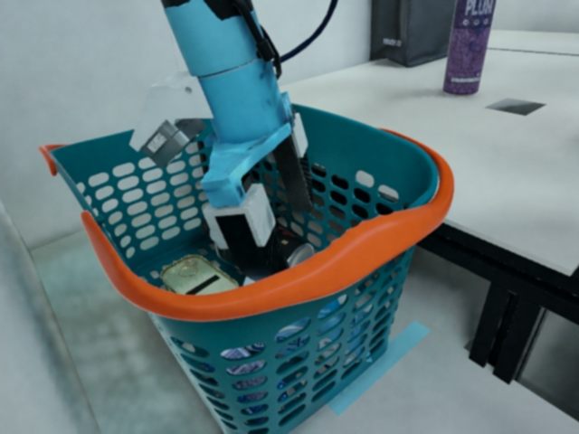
- How much distance separates the camera from the spot at pixel (501, 419), in inches?
- Approx. 13.0 inches
- Quick sanity check: the purple can seen at (463, 53) more than 60 inches out from the camera? Write 1 for yes and 0 for no.
- 0
- State how much farther from the camera the spot at pixel (555, 33) is than the teal basket seen at (303, 288). Measure in inches.
- Approx. 35.5 inches
- What's the range from the camera to the spot at pixel (502, 397), in inches?
- Approx. 13.6 inches
- Distance from the spot at pixel (321, 173) to the teal basket seen at (303, 288), in inches?
- Approx. 10.5 inches
- How long would a straight line from the spot at pixel (501, 419) to the purple can seen at (463, 53) be, in inches?
- Approx. 20.4 inches
- Is the spot at pixel (473, 122) out past 10 inches from the camera? Write 1 for yes and 0 for no.
- 1
